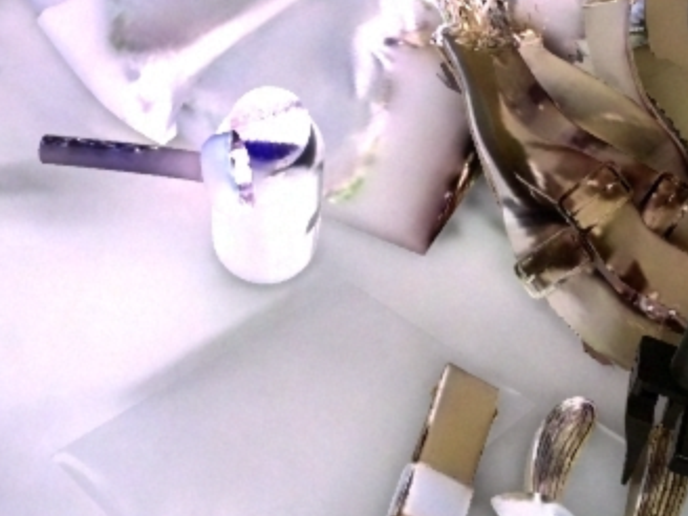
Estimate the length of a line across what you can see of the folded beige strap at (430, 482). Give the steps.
True size ≈ 5.2 cm
Opposite edges: (403, 473), (471, 496)
Apparent size = √((471 − 403)² + (496 − 473)²) = 72 px
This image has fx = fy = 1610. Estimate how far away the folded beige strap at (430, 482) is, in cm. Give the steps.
Distance from the camera = focal length × true size ÷ apparent size = 1610 × 5.2 ÷ 72 = 116.3 cm
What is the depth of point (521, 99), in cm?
126.4
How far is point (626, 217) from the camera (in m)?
1.214
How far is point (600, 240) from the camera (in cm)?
120.7
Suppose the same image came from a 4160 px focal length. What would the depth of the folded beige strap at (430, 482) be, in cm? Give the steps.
Distance from the camera = focal length × true size ÷ apparent size = 4160 × 5.2 ÷ 72 = 300.4 cm
